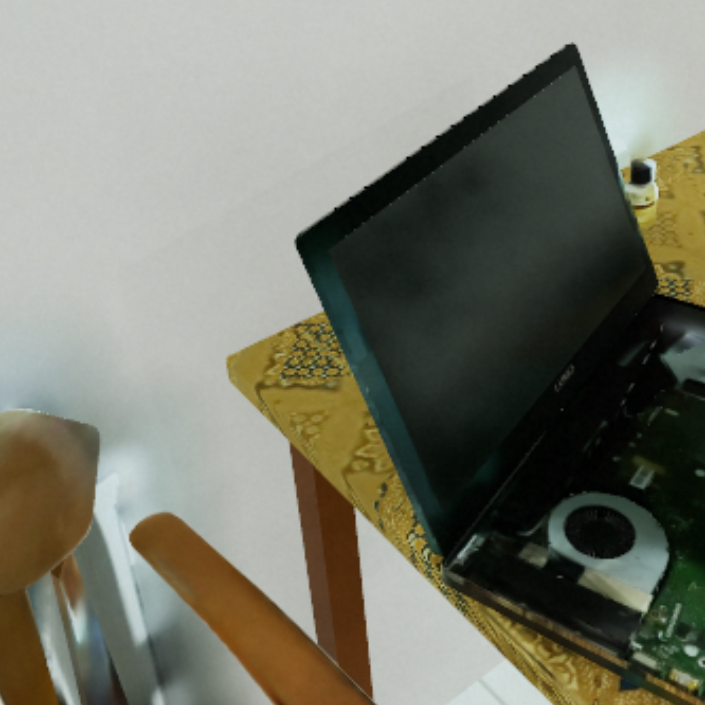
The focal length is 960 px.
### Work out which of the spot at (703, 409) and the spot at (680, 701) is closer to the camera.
The spot at (680, 701)

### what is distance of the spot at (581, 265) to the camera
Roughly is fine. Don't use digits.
Seventy-seven centimetres

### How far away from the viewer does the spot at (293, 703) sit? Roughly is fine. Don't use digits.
Sixty-six centimetres

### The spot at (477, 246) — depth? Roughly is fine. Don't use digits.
Sixty-seven centimetres

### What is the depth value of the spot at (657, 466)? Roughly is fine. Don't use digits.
Sixty-nine centimetres

